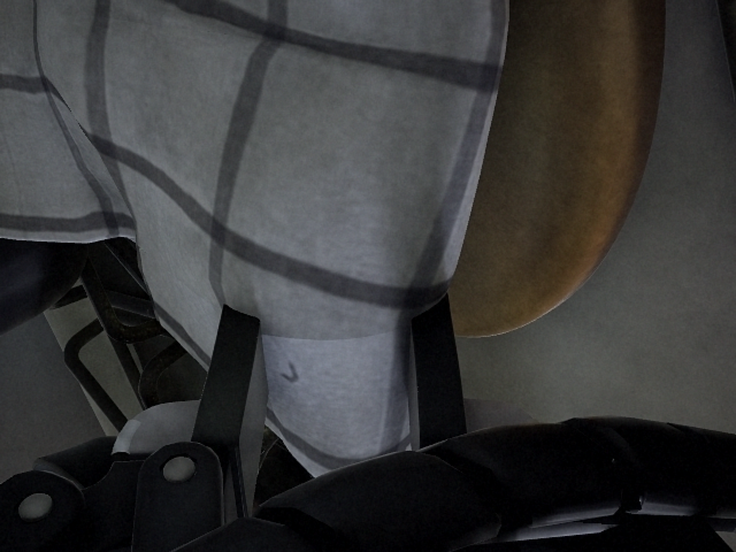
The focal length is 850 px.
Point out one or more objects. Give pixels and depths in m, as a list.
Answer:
- grate [150, 397]: 0.381 m

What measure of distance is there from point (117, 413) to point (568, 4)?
0.369m

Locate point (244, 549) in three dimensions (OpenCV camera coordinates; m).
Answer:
(-0.010, 0.023, 0.071)

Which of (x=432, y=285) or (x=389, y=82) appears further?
(x=432, y=285)

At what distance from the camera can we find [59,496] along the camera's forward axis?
116mm

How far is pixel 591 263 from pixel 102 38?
9.7 cm

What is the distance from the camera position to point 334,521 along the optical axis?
0.074 m

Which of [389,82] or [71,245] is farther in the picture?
[71,245]

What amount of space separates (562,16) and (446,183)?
0.031 meters

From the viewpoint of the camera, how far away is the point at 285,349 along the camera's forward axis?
0.151 metres

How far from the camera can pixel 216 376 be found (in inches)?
5.42

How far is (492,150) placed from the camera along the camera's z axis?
162 mm

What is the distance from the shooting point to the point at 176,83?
14.3cm

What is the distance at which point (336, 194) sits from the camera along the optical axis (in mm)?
134

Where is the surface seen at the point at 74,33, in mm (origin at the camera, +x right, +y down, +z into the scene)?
(-54, -44, 155)

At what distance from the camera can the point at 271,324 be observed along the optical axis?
149 millimetres

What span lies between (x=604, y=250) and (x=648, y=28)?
0.145 feet

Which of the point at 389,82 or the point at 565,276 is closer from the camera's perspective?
the point at 389,82
